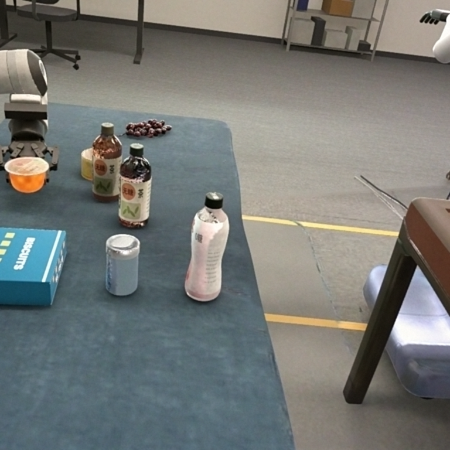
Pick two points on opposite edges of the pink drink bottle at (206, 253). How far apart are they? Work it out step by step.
Actual span: about 5.5 cm
Edges: (191, 252), (222, 255)
Apparent span = sqrt((222 - 191)^2 + (255 - 252)^2) = 31 px
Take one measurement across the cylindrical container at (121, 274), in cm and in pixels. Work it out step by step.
Actual span: about 5.5 cm
Edges: (106, 274), (137, 275)
Apparent span = sqrt((137 - 106)^2 + (275 - 274)^2) = 31 px
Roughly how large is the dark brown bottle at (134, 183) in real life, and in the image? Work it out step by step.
Actual span: about 15.8 cm
Edges: (132, 227), (136, 156)
Apparent span = sqrt((136 - 132)^2 + (227 - 156)^2) = 71 px
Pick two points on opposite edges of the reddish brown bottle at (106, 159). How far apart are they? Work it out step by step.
Actual span: about 15.9 cm
Edges: (106, 134), (106, 201)
Apparent span = 201 - 134 = 67 px
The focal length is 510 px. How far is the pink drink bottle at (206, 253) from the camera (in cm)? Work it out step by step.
Distance = focal length * actual span / apparent span = 510 * 5.5 / 31 = 90.5 cm
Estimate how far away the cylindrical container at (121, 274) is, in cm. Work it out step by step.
Distance = focal length * actual span / apparent span = 510 * 5.5 / 31 = 90.5 cm
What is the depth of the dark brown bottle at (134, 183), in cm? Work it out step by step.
Distance = focal length * actual span / apparent span = 510 * 15.8 / 71 = 113.5 cm
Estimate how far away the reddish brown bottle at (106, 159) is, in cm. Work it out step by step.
Distance = focal length * actual span / apparent span = 510 * 15.9 / 67 = 121.0 cm
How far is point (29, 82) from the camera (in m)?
1.17
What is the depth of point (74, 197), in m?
1.20
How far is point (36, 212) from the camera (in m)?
1.12
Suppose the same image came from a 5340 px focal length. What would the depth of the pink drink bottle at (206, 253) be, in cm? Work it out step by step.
Distance = focal length * actual span / apparent span = 5340 * 5.5 / 31 = 947.4 cm
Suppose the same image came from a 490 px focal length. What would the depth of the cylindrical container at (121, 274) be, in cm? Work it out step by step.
Distance = focal length * actual span / apparent span = 490 * 5.5 / 31 = 86.9 cm
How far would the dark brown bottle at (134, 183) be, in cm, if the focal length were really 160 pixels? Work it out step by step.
Distance = focal length * actual span / apparent span = 160 * 15.8 / 71 = 35.6 cm
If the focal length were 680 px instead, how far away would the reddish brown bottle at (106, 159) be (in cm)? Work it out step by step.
Distance = focal length * actual span / apparent span = 680 * 15.9 / 67 = 161.4 cm
